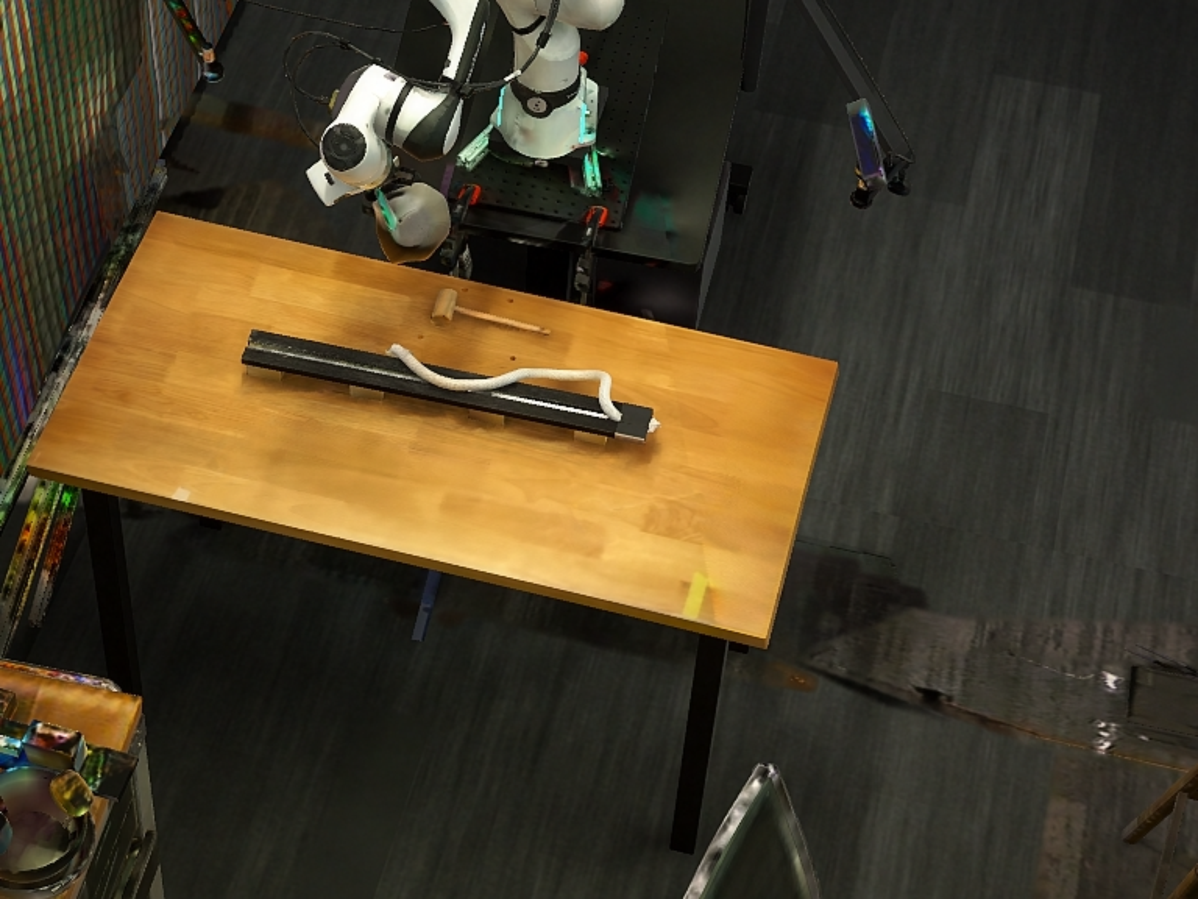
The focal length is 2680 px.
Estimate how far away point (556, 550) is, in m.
4.19
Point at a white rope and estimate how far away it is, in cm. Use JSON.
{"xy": [588, 373], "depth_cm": 438.1}
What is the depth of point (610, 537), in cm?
421.7
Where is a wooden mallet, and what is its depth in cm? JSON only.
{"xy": [442, 319], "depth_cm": 447.2}
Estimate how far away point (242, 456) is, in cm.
428.3
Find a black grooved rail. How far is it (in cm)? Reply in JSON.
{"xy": [523, 398], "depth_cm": 433.2}
